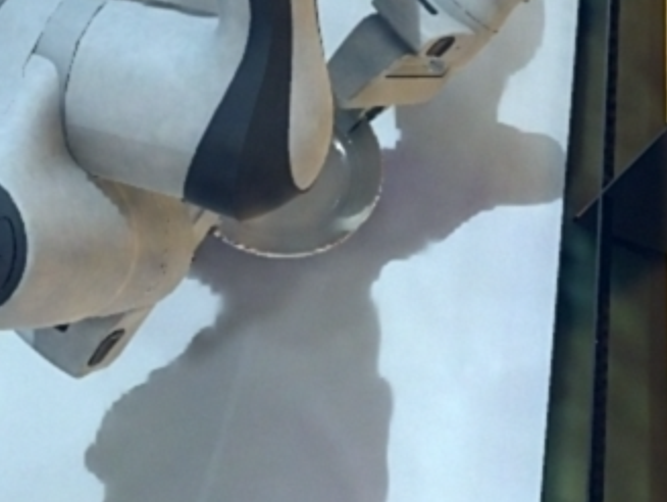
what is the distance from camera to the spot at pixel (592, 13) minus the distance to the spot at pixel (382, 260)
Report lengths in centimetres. by 24.6 cm
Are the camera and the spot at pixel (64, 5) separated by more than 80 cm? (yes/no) no
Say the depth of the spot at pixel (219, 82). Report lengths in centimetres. Roughly 34.6 cm from the viewpoint.
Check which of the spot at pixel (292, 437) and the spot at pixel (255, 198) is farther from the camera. Probably the spot at pixel (292, 437).
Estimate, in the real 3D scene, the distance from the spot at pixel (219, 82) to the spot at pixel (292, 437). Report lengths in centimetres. About 41.6 cm.
